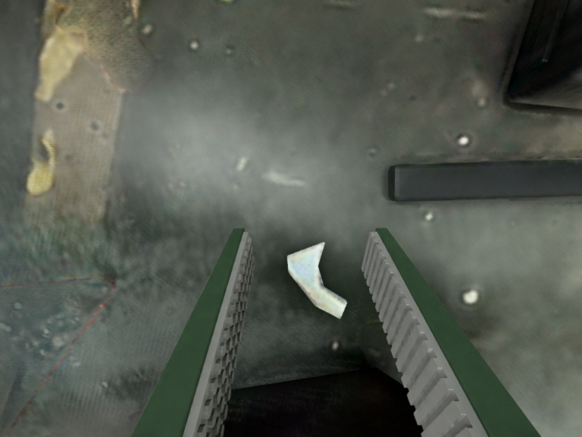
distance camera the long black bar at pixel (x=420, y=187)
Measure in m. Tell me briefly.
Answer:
Somewhere near 0.129 m.
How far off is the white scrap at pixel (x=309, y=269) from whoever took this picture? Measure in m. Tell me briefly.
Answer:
Close to 0.144 m.
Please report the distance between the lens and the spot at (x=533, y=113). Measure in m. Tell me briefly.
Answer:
About 0.135 m.
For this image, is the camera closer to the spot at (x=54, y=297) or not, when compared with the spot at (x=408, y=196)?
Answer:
No
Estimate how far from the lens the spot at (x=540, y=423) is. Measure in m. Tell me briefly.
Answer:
It's about 0.156 m away.
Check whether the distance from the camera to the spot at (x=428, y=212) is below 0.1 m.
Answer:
No
